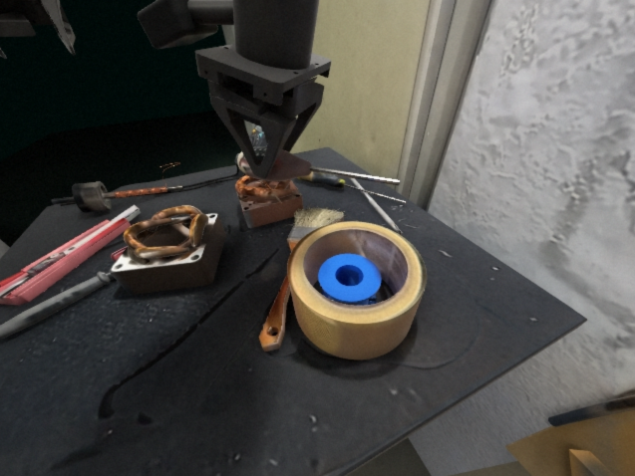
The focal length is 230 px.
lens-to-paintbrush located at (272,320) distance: 19 centimetres
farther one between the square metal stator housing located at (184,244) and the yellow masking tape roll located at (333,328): the square metal stator housing
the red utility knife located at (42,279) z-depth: 24 centimetres
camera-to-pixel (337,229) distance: 21 centimetres
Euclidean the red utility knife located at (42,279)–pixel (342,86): 51 centimetres
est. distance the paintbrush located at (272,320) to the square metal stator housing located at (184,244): 11 centimetres
